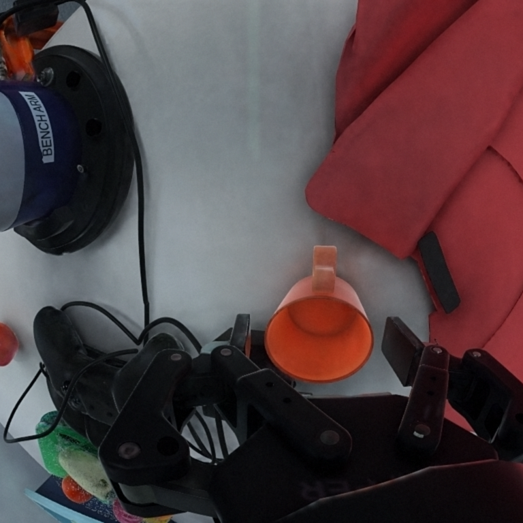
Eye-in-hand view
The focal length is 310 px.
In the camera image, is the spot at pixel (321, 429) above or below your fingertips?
below

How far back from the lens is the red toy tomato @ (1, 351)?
266 mm

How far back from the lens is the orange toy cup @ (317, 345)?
192 mm

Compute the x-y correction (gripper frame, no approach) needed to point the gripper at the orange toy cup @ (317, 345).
5 mm right; 24 mm down

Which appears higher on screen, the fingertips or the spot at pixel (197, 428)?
the fingertips

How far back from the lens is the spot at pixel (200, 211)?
185 mm

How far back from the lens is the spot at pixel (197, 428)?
273 mm

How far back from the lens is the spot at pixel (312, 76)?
142 mm

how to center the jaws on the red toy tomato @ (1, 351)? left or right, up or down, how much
345 mm left; 93 mm down

